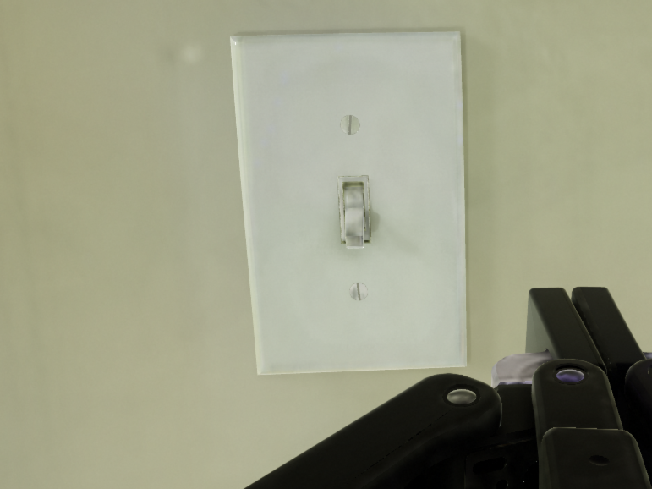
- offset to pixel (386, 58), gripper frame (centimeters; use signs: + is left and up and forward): [4, 4, 13]
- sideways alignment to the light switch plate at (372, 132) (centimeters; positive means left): 5
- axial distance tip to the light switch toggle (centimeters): 12
